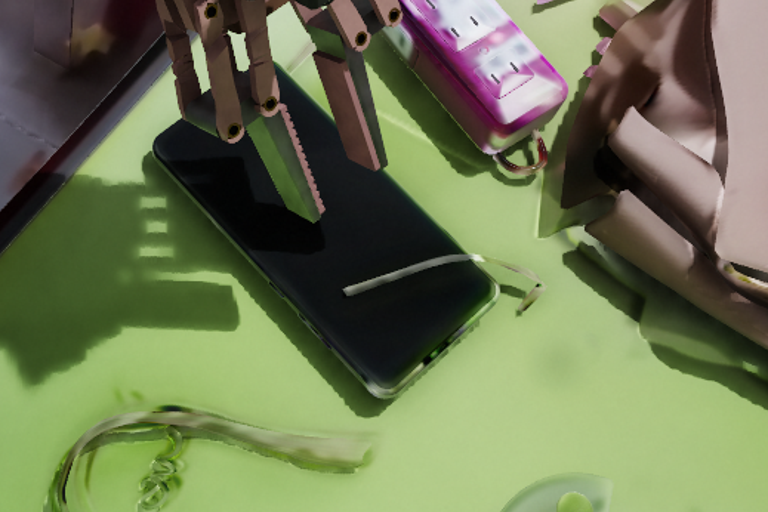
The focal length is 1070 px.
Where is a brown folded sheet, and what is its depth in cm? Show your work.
Position in the image: (628, 228)
Edge pixels: (676, 292), (702, 254)
Apparent size = √((702 − 676)² + (292 − 254)²) = 46 px
Real size ≈ 2.3 cm
Distance from the camera = focal length × real size ÷ apparent size = 1070 × 2.3 ÷ 46 = 53.5 cm
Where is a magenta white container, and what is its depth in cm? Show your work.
Position in the image: (463, 30)
Edge pixels: (439, 103), (521, 31)
Apparent size = √((521 − 439)² + (103 − 31)²) = 109 px
Real size ≈ 5.4 cm
Distance from the camera = focal length × real size ÷ apparent size = 1070 × 5.4 ÷ 109 = 53.0 cm
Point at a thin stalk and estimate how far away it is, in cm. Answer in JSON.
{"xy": [413, 270], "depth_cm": 49.6}
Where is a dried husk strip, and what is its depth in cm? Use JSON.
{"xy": [315, 449], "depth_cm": 47.0}
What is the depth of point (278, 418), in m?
0.481
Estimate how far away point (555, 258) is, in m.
0.527
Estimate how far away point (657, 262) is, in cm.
50.1
